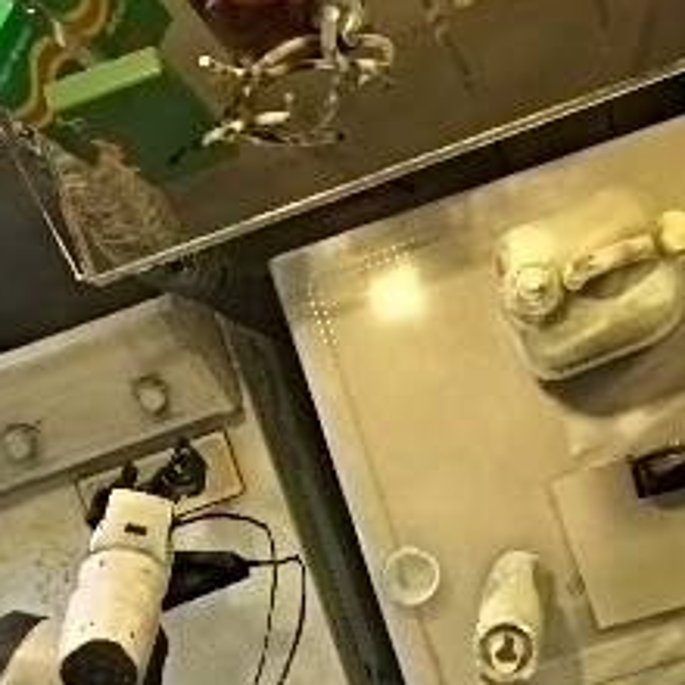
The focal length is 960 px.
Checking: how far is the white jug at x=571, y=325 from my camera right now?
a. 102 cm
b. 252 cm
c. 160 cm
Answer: a
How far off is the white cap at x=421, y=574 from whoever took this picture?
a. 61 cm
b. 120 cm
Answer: b
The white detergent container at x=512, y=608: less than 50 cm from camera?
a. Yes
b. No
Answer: b
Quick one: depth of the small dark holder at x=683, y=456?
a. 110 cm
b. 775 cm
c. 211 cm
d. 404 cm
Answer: a
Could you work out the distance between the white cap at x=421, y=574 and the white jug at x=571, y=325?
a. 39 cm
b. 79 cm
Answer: a
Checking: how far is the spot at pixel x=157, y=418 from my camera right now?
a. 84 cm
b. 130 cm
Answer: b
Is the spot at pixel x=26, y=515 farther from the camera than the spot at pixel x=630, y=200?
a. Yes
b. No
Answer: a
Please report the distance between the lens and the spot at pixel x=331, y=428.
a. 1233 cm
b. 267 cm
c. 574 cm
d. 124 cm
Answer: d
